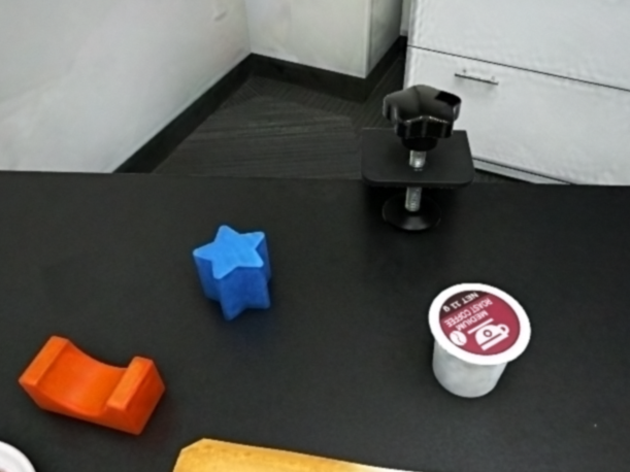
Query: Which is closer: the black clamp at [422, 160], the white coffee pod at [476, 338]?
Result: The white coffee pod, I think.
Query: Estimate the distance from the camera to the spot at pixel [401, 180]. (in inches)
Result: Close to 13.9 inches.
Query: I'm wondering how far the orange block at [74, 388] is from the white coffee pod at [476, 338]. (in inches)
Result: Around 8.3 inches, point to point.
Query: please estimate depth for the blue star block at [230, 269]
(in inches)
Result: 12.3 inches or so.
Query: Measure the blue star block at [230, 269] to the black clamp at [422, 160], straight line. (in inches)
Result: My estimate is 5.7 inches.
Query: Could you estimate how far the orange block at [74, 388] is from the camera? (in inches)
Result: I'd estimate 11.5 inches.
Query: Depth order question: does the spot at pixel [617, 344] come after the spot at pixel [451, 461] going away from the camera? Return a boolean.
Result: True
